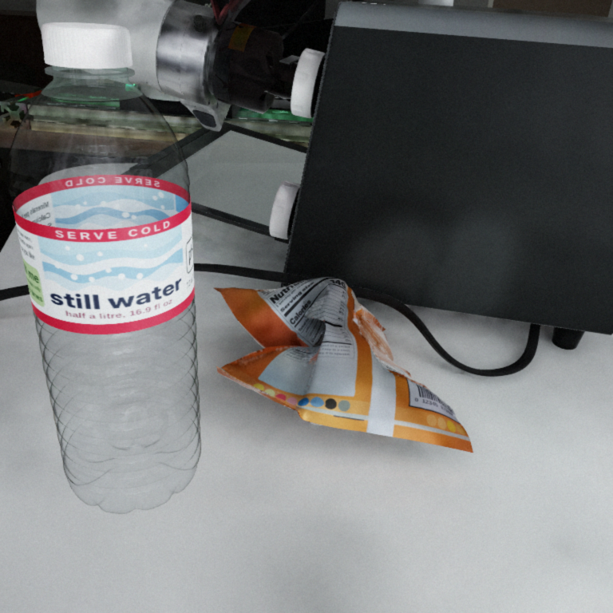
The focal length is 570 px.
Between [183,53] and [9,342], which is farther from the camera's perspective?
[183,53]

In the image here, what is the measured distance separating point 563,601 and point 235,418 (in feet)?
0.580

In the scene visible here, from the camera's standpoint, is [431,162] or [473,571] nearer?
[473,571]

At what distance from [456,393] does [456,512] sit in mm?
95

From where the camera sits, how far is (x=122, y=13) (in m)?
0.524

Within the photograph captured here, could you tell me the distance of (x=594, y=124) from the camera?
31.9 centimetres

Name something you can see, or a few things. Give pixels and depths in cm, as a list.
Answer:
- orange packet [343,373]: 27.8 cm
- oven power cord [377,295]: 38.6 cm
- clear water bottle [131,289]: 20.0 cm

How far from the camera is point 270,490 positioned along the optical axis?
0.273 m

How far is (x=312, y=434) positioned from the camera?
0.310 metres

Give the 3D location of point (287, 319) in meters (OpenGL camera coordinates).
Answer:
(-0.011, -0.008, -0.335)

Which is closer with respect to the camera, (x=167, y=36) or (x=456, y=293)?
(x=456, y=293)

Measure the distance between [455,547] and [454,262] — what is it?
0.185m

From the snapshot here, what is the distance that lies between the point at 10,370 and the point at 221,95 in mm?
332

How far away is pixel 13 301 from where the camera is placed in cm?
41.4

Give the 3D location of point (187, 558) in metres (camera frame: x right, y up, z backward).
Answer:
(-0.050, -0.105, -0.238)

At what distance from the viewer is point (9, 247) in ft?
1.620

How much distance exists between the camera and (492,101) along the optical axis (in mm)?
324

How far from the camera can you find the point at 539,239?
1.165 feet
